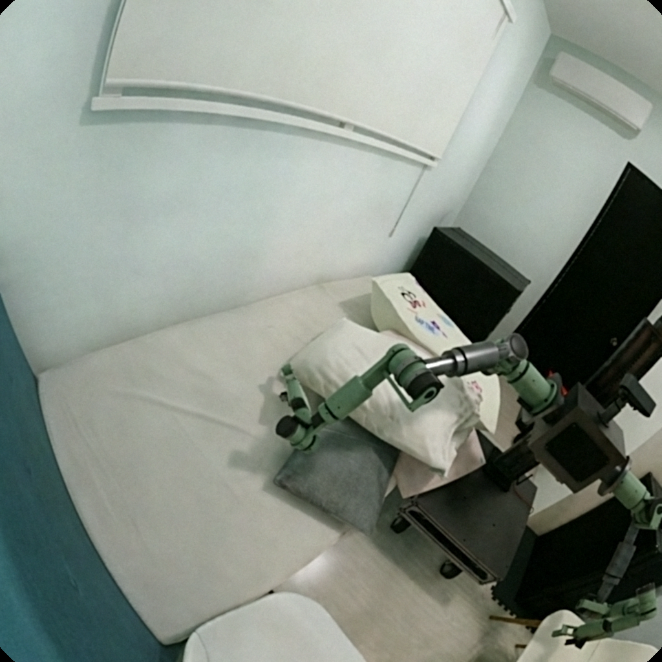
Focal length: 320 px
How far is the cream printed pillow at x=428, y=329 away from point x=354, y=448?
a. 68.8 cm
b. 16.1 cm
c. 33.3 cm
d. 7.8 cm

a

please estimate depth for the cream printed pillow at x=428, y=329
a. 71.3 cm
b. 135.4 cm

b

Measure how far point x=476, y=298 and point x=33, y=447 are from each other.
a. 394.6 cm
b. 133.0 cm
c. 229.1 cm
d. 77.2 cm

c

